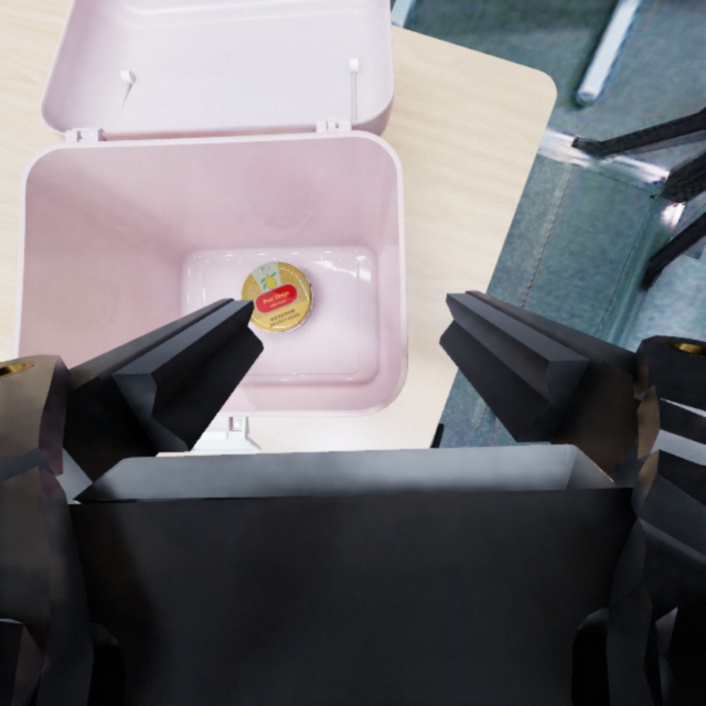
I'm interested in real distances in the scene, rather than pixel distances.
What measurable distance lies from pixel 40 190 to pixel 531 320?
26.2 centimetres

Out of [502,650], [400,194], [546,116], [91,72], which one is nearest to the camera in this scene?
[502,650]

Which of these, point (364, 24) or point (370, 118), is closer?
point (370, 118)

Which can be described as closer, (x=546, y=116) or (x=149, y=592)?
(x=149, y=592)

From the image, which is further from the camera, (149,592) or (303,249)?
(303,249)

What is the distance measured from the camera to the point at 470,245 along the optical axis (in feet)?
0.83

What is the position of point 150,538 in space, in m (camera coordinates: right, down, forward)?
(-0.017, 0.015, 0.019)

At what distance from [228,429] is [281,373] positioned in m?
0.13

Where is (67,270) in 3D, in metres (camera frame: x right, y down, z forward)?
(-0.186, -0.053, 0.154)

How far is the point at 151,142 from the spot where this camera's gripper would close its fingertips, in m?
0.15

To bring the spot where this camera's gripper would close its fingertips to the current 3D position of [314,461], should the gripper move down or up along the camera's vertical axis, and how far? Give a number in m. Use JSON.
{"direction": "down", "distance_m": 0.030}

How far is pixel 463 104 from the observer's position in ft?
0.85

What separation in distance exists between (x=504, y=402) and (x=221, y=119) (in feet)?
0.78

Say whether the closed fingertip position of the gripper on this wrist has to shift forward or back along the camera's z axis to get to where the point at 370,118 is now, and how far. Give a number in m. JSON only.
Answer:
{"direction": "forward", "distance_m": 0.024}

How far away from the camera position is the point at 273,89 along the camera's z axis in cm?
16.8

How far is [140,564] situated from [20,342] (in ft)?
0.68

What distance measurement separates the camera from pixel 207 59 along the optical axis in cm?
17.9

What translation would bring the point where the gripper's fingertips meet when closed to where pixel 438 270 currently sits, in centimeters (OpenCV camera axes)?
(9.3, -7.0, 14.5)

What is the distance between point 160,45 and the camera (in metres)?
0.18

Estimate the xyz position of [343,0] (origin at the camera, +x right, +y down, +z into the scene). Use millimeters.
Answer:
(-7, -266, 178)

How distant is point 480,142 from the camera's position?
0.843 ft

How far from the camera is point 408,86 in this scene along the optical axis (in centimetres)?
26.2

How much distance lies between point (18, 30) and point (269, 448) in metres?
0.57

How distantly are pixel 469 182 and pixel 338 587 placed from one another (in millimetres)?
337

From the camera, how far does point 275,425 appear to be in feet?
0.83

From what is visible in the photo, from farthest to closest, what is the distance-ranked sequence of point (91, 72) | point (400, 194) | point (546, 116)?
point (546, 116) → point (91, 72) → point (400, 194)

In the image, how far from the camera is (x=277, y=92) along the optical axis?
167mm
